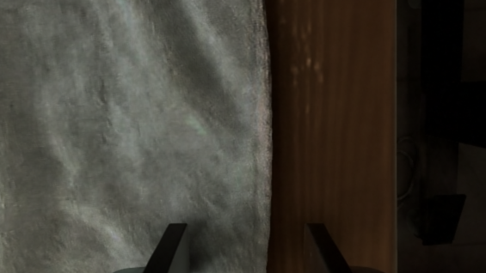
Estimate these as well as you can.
Operator: From the tips of the fingers, how far forward along the approach axis is the spot at pixel (283, 33) (millimeters)?
Robot: 8mm
Operator: Current distance from fingertips to the spot at pixel (310, 45) (millimeters)?
Robot: 81mm
Operator: For the tool to point directly at the spot at pixel (283, 33), does it move up or down in the camera picture?
Robot: up
Operator: Quick one: lateral offset from the jaws to the spot at pixel (283, 33) (millimeters)?
Robot: right by 14mm
